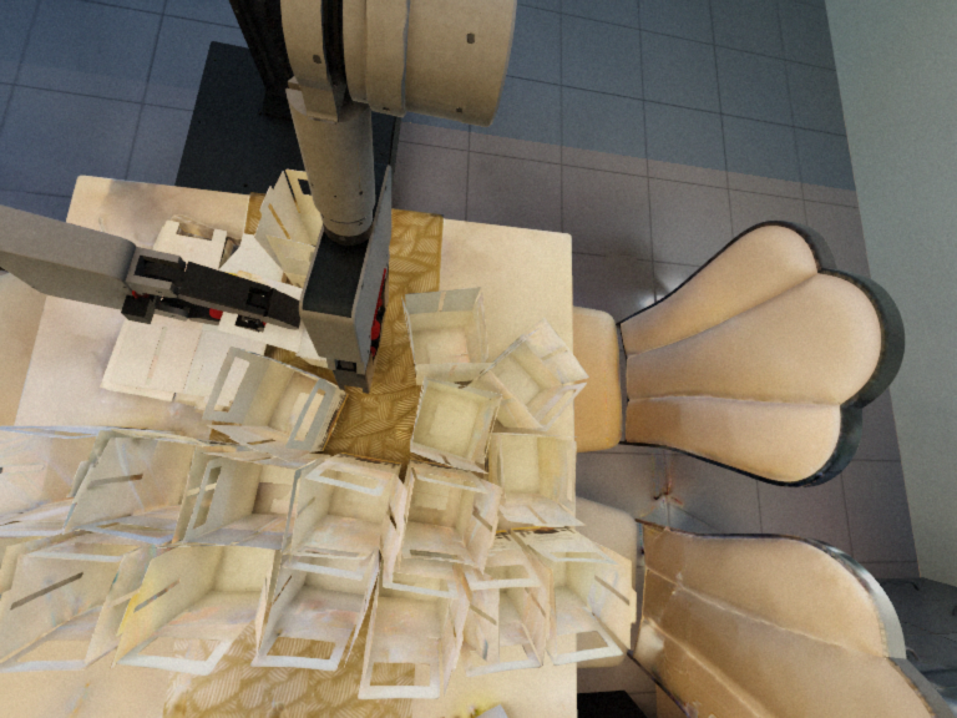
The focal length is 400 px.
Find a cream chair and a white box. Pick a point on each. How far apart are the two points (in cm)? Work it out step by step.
Cream chair: pixel (722, 390), depth ≈ 73.5 cm
White box: pixel (460, 354), depth ≈ 73.3 cm
Offset across the image ≈ 48.7 cm
Depth offset = 73.5 − 73.3 = 0.2 cm
Total distance = √(offset across the image² + depth offset²) = √(48.7² + 0.2²) = 48.7 cm
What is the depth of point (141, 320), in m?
0.494
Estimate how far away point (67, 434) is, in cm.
53.9
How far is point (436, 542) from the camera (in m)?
0.574
